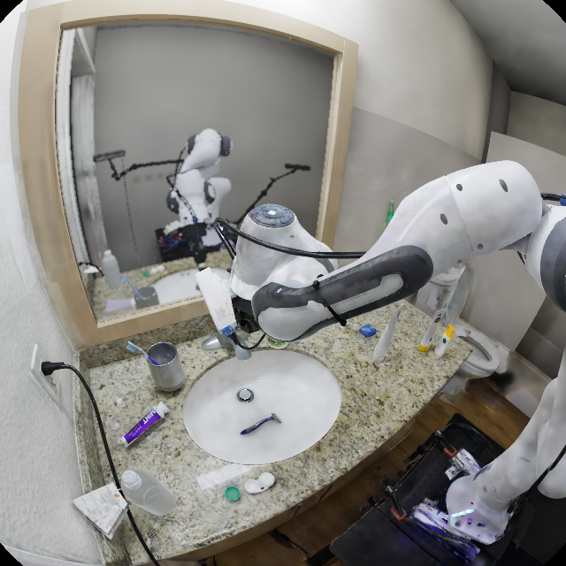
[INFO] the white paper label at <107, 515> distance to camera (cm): 24.2
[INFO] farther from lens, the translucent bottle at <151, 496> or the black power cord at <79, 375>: black power cord
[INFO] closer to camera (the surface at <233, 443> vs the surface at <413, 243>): surface at <413, 243>
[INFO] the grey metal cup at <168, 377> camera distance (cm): 55.8
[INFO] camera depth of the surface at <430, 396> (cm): 62.4
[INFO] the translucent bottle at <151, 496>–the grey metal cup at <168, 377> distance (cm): 30.4
